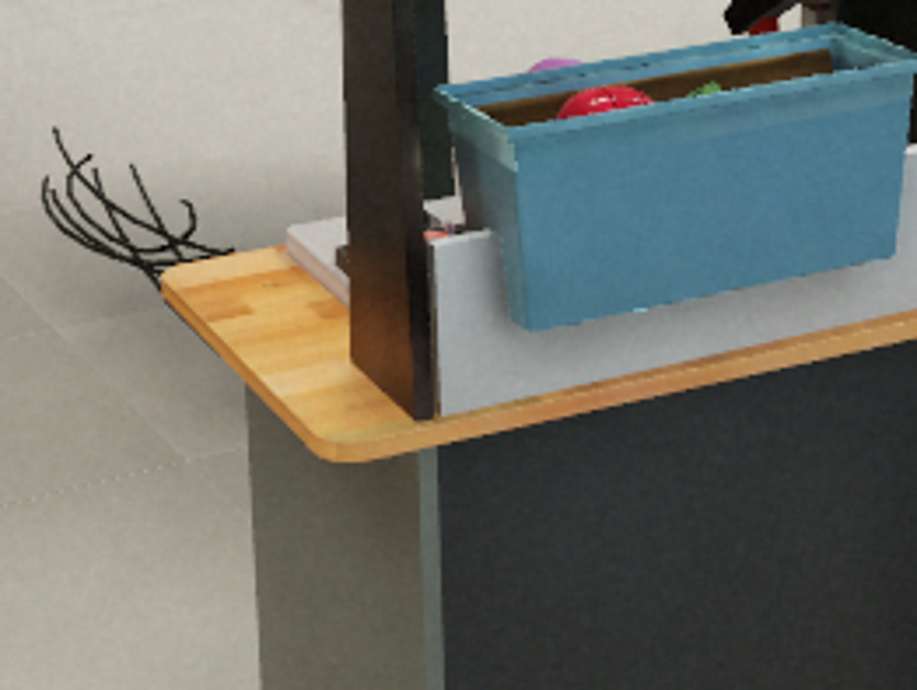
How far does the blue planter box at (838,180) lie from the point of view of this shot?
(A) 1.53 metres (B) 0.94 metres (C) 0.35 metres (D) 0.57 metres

(A)

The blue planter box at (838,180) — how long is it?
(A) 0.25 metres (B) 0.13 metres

(A)

